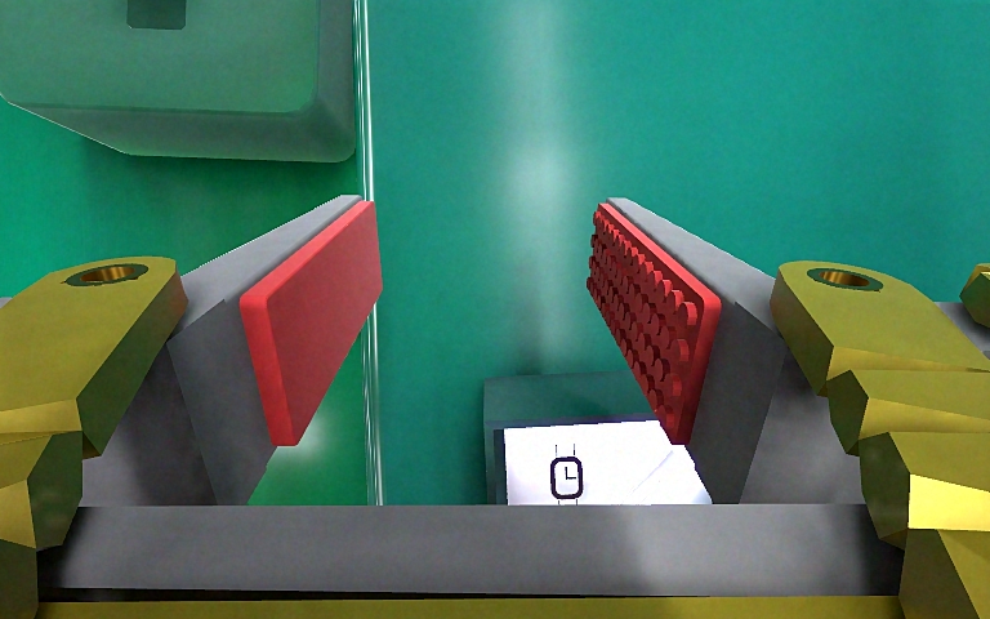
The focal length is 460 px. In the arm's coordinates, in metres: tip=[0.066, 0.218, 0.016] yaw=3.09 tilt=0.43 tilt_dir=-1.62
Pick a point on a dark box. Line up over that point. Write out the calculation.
Dark box: pixel (614, 396)
Where the gripper would land: (484, 273)
Gap right in the image ≈ 0.038 m
Gap up in the image ≈ -0.041 m
Image right, in the arm's axes = (cos(yaw), sin(yaw)) = (cos(3.09), sin(3.09)) = (-0.999, 0.052)
Image up, in the arm's axes = (-sin(yaw), cos(yaw)) = (-0.052, -0.999)
Move = gap right × image right + gap up × image up = 0.038 × (-0.999, 0.052) + (-0.041) × (-0.052, -0.999) = (-0.036, 0.043) m
Goal = tip + move = (0.066, 0.218) + (-0.036, 0.043) = (0.030, 0.261) m
Length of the move = √((-0.036)² + 0.043²) = 0.056 m
Lined up already (within 0.02 m)? 0.056 ≥ 0.02, so no
